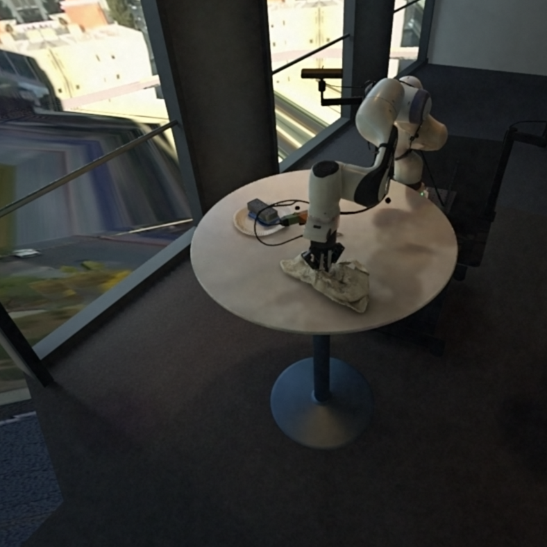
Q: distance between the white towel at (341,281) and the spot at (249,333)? 1.43m
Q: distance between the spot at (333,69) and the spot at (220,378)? 1.66m
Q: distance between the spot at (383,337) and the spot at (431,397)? 0.44m
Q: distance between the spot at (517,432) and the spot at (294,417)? 1.06m
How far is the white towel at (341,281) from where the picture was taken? 1.24m
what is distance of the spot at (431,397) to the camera 2.17m
